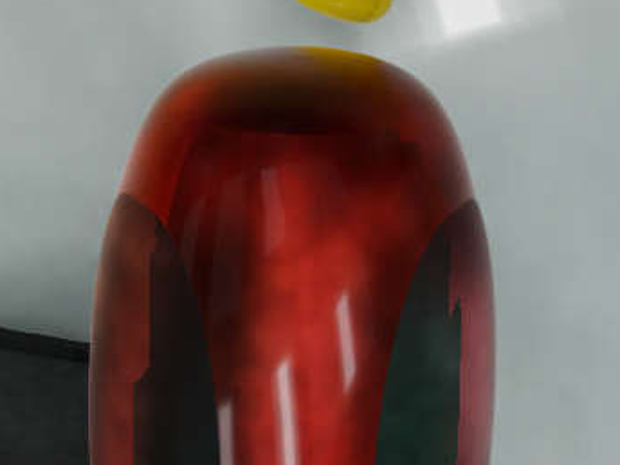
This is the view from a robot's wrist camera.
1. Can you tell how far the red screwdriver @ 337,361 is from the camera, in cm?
8.9cm
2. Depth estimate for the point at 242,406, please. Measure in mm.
90mm
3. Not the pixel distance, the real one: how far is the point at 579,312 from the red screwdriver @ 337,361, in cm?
8.7cm
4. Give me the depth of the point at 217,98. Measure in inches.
3.6in
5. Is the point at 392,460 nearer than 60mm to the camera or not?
no
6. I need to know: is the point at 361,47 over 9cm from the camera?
yes
